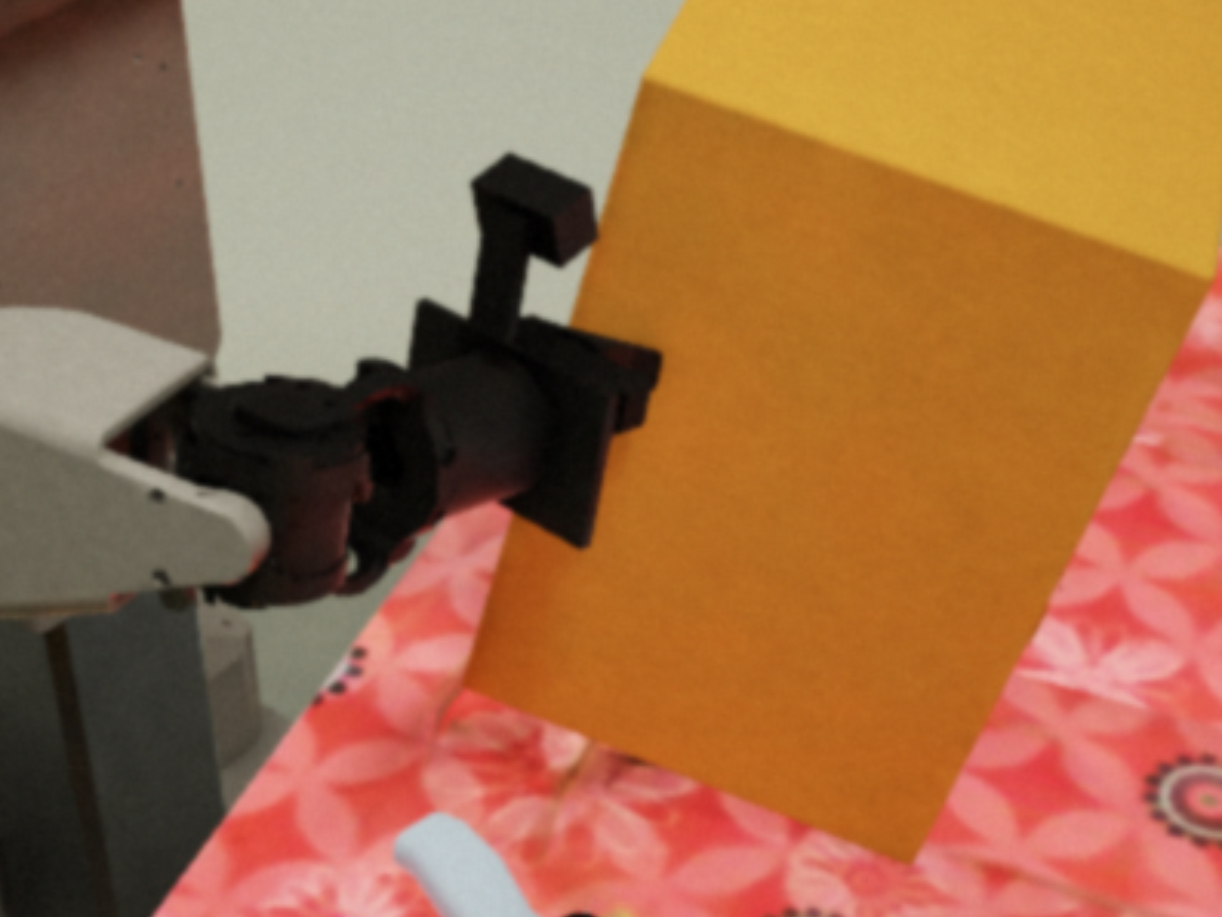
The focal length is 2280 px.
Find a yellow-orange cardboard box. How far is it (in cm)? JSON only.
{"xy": [921, 60], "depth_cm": 93.9}
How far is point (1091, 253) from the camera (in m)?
0.868
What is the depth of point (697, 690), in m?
1.058
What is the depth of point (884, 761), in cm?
104.4
